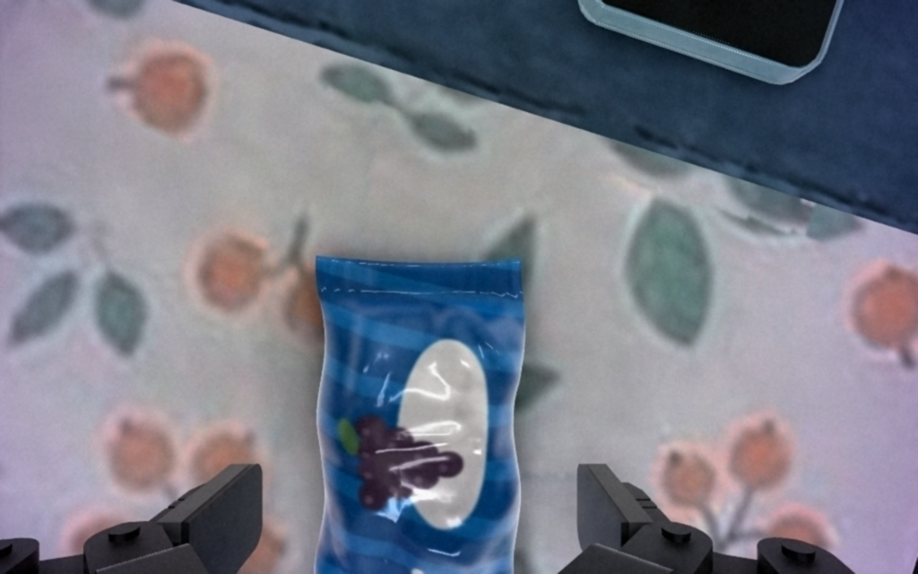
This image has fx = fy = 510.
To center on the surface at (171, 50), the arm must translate left.
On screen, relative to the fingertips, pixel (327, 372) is higher.
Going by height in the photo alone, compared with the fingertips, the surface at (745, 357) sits higher.
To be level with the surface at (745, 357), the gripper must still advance 1.9 centimetres.
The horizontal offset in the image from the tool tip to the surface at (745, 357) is 10.1 centimetres right.
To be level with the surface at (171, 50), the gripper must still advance 1.8 centimetres.
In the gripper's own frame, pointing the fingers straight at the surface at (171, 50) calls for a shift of 8.0 centimetres left and 13.2 centimetres up.
